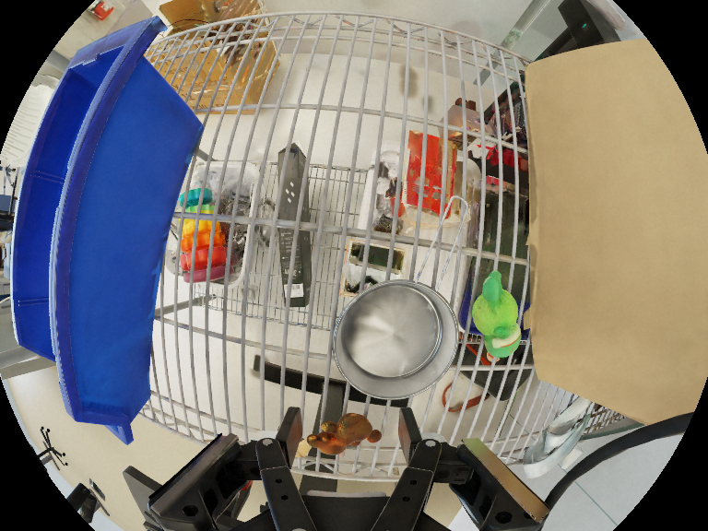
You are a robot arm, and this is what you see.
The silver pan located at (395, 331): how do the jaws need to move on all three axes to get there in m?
Right by 0.037 metres / up by 0.042 metres / forward by 0.064 metres.
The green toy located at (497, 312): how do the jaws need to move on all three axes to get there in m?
Right by 0.116 metres / up by 0.060 metres / forward by 0.034 metres.
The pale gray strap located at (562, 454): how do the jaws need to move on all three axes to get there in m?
Right by 0.283 metres / down by 0.156 metres / forward by 0.050 metres.
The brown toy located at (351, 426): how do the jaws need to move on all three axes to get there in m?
Right by 0.001 metres / down by 0.039 metres / forward by 0.044 metres.
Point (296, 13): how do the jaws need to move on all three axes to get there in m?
Left by 0.066 metres / up by 0.397 metres / forward by 0.045 metres.
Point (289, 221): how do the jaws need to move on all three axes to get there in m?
Left by 0.051 metres / up by 0.134 metres / forward by 0.061 metres.
